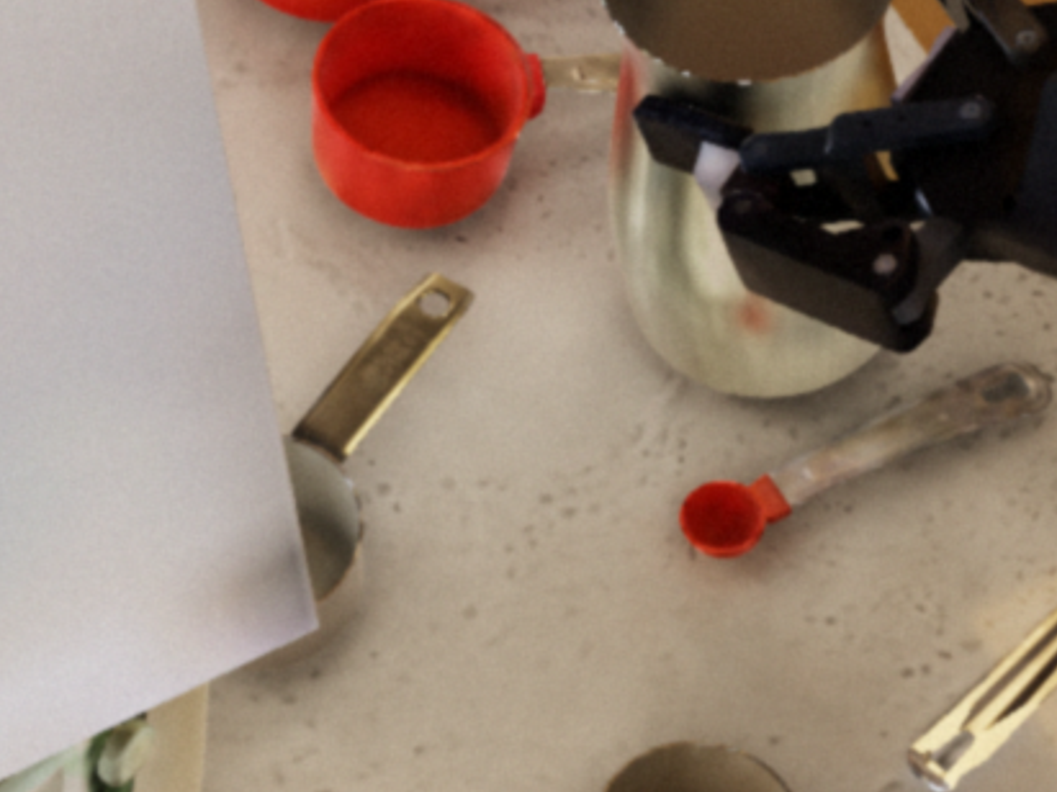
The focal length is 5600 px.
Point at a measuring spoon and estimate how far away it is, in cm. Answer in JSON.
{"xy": [759, 505], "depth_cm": 154.5}
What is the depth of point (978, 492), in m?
1.553
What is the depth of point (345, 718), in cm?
153.5
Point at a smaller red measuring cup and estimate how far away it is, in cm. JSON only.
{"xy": [402, 68], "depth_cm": 164.5}
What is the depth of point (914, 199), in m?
1.436
